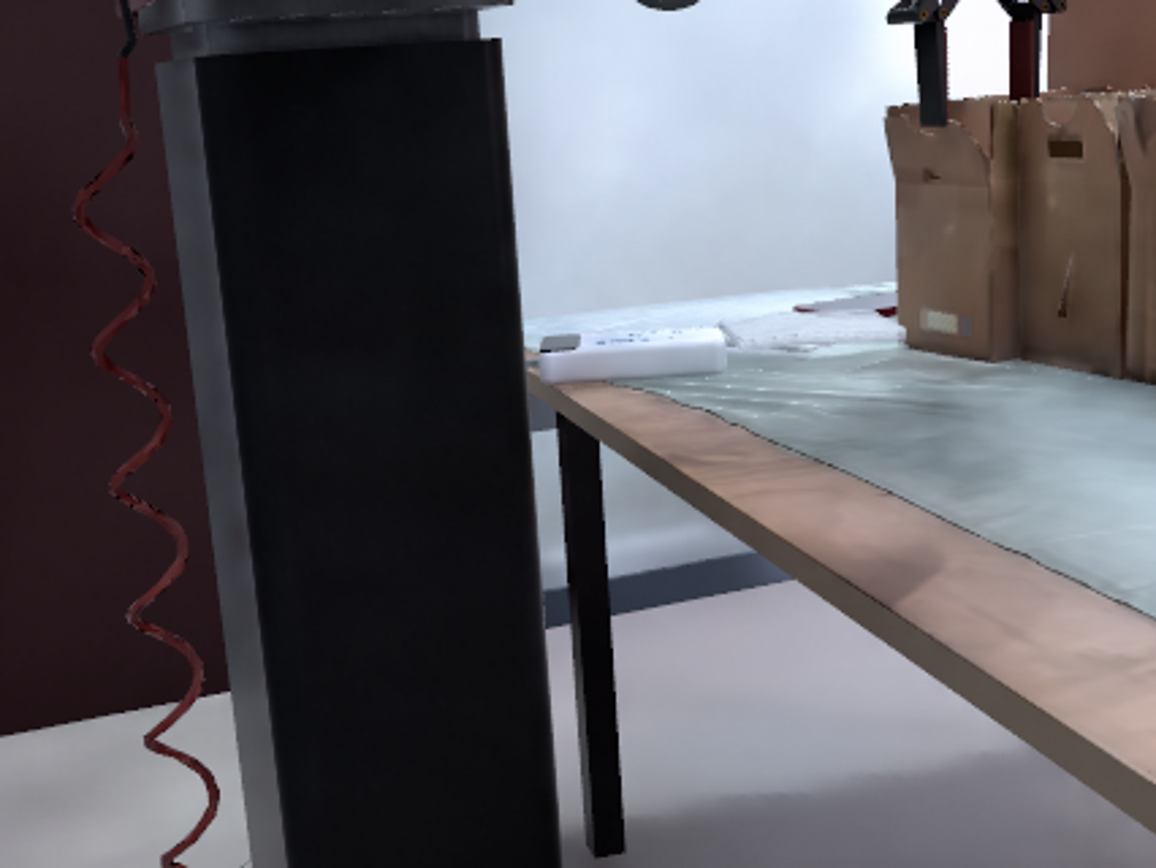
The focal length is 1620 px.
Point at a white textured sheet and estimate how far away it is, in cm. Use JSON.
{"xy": [815, 326], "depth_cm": 126.5}
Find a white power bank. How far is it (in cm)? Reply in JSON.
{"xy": [685, 345], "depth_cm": 125.8}
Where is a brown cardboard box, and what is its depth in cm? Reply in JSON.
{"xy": [953, 242], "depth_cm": 125.4}
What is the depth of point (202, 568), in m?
2.052
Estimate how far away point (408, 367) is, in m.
0.838
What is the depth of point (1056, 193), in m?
1.178
